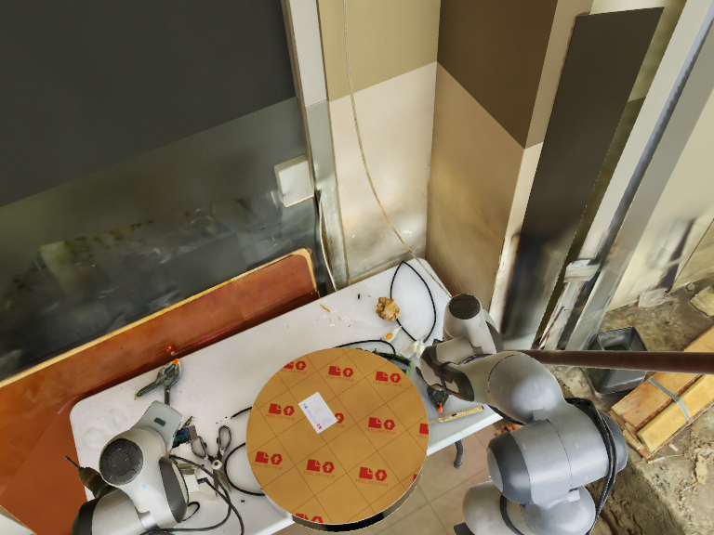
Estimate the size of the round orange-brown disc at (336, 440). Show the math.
Actual size ≈ 48.2 cm
Endpoints: (256, 480), (422, 398)
Size in the image = √((422 - 256)² + (480 - 398)²) = 185 px
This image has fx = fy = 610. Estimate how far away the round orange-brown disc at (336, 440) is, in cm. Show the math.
Distance = focal length · actual size / size in the image = 610 · 48.2 / 185 = 158.9 cm
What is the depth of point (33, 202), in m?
1.335
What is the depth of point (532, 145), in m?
1.328
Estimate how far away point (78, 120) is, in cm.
125.2
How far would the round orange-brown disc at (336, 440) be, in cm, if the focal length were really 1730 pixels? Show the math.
Distance = focal length · actual size / size in the image = 1730 · 48.2 / 185 = 450.7 cm
